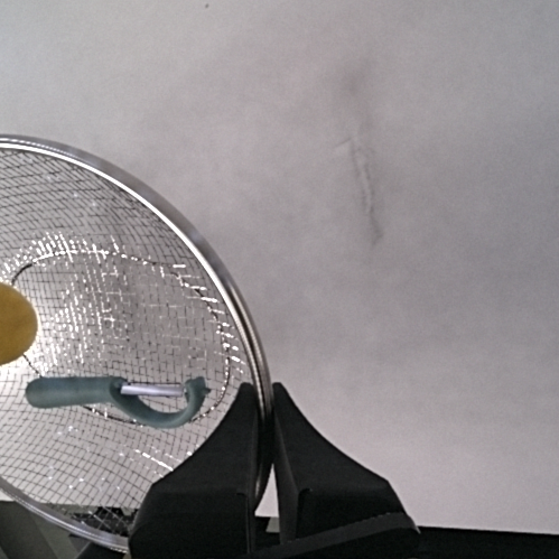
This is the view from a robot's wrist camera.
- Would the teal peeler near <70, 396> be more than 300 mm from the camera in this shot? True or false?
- False.
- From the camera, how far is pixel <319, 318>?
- 195 mm.
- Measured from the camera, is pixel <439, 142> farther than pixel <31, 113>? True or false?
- False.
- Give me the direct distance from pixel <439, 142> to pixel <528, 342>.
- 112 mm.
